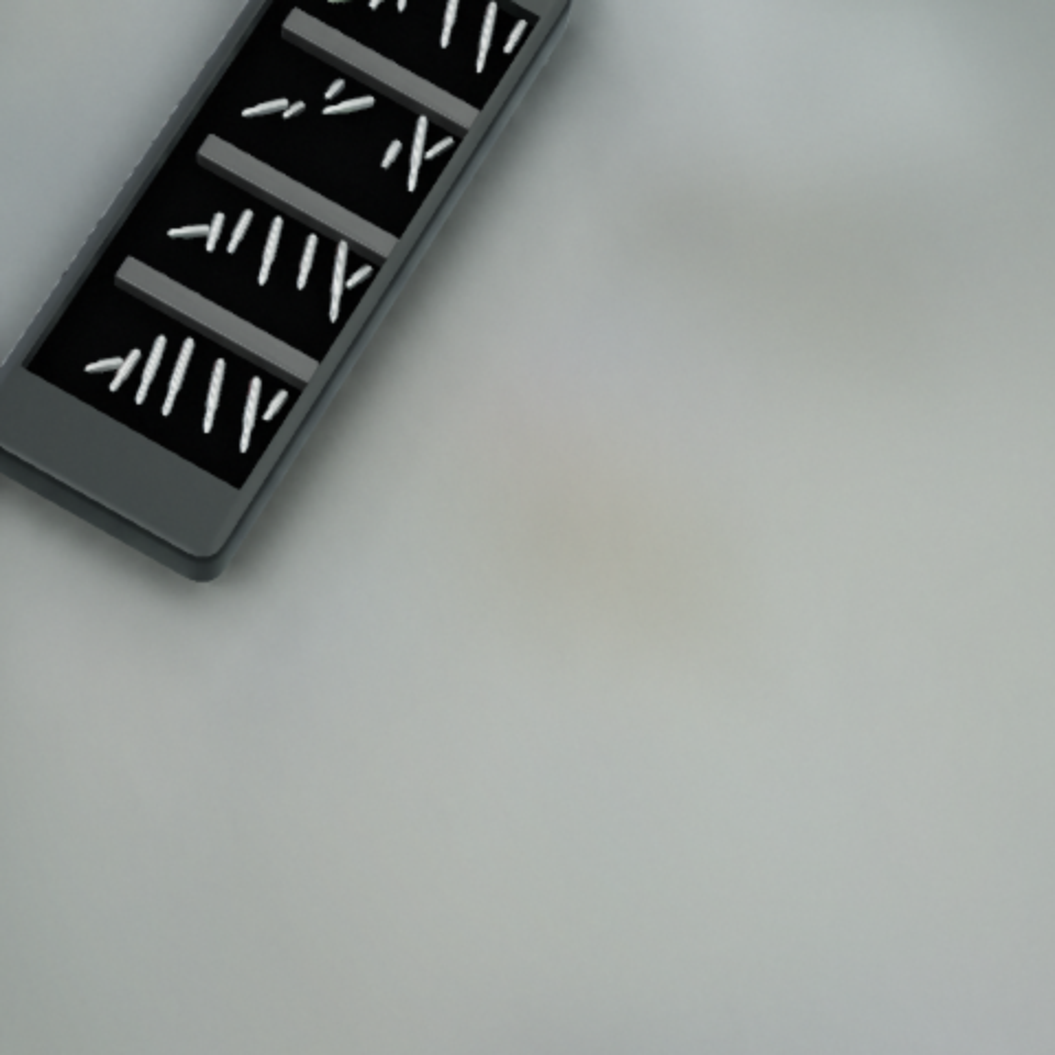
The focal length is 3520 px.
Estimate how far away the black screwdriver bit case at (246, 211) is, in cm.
68.9
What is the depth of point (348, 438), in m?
0.700
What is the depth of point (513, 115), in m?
0.728
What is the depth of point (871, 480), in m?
0.714
